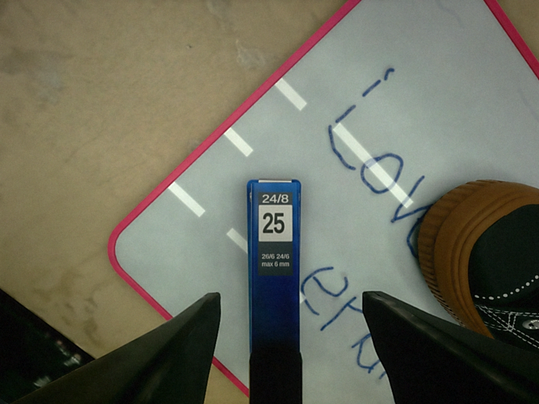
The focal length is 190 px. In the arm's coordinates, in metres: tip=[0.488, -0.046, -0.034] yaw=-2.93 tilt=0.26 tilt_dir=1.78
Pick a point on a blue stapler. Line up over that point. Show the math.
Blue stapler: at (273, 239)
Going straight down, the gripper lands at: (290, 307)
Error right in the picture ≈ -0.009 m
Error up in the picture ≈ 0.032 m
Picture right, in the arm's axes = (cos(yaw), sin(yaw)) = (cos(-2.93), sin(-2.93)) = (-0.978, -0.210)
Picture up, in the arm's axes = (-sin(yaw), cos(yaw)) = (0.210, -0.978)
Move = error right × picture right + error up × picture up = -0.009 × (-0.978, -0.210) + 0.032 × (0.210, -0.978) = (0.016, -0.029) m
Goal = tip + move = (0.488, -0.046) + (0.016, -0.029) = (0.504, -0.075) m
Length of the move = √(0.016² + (-0.029)²) = 0.033 m
Already lined up (within 0.02 m)? 0.033 ≥ 0.02, so no
